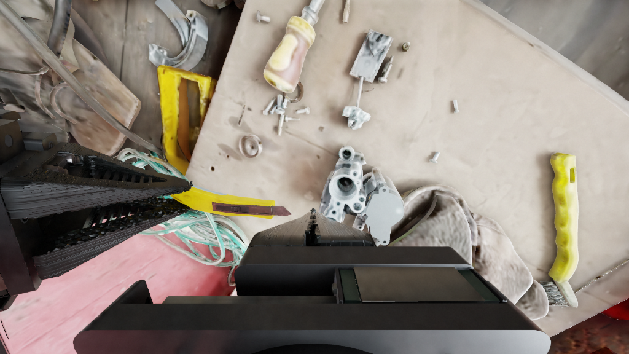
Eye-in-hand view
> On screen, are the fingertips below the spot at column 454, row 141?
Yes.
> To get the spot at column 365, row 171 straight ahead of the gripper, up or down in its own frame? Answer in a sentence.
It's up in the gripper's frame.
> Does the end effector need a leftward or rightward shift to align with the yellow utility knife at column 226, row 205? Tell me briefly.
Easy: left.
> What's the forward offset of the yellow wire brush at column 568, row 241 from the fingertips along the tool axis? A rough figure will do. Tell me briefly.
Roughly 0.02 m.
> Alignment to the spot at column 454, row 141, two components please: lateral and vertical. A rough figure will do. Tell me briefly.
Approximately 0.13 m right and 0.05 m up.
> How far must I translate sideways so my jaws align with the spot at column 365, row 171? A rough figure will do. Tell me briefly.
Maybe 0.06 m right.
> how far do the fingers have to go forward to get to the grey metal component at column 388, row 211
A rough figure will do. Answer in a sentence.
I'd say 0.01 m.
